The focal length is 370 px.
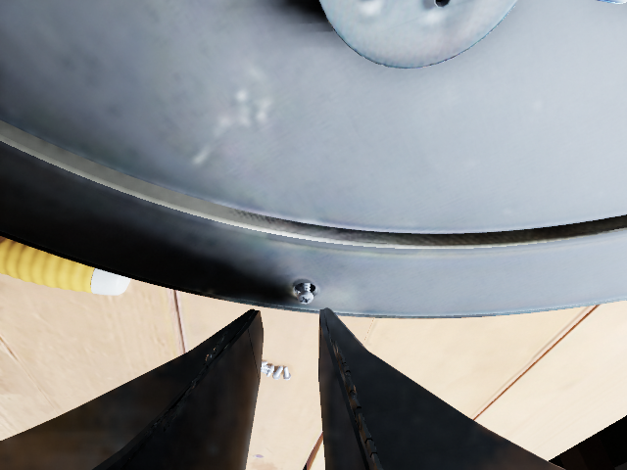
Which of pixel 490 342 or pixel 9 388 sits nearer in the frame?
pixel 490 342

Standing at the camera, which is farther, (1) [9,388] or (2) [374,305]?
(1) [9,388]

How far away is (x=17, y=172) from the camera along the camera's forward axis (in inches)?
3.24

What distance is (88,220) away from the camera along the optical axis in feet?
0.30

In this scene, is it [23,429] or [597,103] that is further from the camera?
[23,429]

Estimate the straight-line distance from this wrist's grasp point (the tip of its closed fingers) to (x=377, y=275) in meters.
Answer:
0.03

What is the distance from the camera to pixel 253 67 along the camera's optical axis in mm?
66

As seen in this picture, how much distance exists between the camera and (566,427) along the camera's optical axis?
0.841 ft

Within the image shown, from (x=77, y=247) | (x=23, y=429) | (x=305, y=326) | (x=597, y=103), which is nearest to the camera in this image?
(x=597, y=103)

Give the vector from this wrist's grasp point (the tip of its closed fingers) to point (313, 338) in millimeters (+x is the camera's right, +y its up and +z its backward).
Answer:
(7, -35, -91)

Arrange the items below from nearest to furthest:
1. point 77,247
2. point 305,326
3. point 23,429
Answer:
point 77,247 → point 305,326 → point 23,429

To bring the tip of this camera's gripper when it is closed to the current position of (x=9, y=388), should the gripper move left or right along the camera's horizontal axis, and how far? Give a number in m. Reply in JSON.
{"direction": "left", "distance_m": 0.185}

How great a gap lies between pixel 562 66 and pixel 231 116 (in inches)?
2.40

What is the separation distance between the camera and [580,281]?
0.338 ft

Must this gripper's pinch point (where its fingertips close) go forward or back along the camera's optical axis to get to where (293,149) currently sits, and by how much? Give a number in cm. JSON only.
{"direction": "back", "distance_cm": 2.0}

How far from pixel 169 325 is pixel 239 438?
4.82 inches

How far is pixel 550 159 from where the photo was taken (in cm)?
7.8

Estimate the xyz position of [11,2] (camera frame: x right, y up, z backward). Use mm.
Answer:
(-49, 38, -60)

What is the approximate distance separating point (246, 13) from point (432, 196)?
53 mm

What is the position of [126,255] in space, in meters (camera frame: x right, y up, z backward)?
(-0.050, -0.005, -0.099)

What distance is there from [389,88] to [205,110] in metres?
0.04

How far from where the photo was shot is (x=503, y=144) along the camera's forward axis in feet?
0.25

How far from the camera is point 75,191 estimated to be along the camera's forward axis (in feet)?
0.28

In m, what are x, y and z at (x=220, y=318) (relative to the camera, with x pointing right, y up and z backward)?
(-0.045, -0.041, -0.178)

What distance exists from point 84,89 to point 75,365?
19.9 cm

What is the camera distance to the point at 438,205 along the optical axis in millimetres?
86

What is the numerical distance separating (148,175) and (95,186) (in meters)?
0.01
